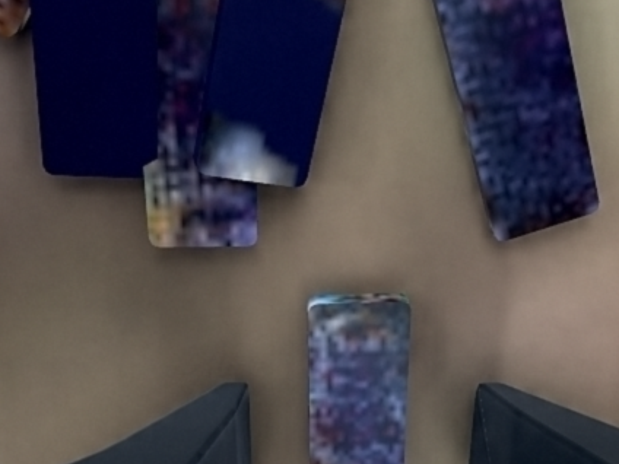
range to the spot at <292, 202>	8.5 centimetres
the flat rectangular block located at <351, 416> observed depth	9.1 centimetres
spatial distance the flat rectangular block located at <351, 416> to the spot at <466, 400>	1.3 centimetres
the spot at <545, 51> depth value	7.9 centimetres
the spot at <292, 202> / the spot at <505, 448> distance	3.0 centimetres
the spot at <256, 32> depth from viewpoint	7.5 centimetres
